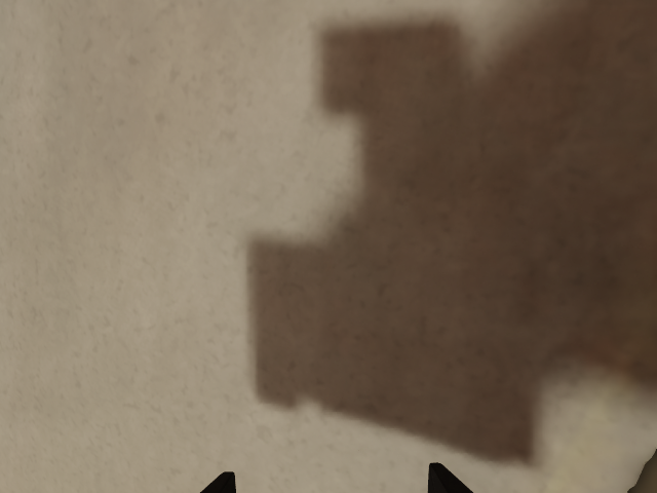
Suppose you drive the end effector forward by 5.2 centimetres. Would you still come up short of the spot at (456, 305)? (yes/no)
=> no
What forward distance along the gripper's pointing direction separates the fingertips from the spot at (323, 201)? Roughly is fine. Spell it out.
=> six centimetres
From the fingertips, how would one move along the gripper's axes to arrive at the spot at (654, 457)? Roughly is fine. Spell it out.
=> right: nine centimetres / up: zero centimetres / forward: one centimetre
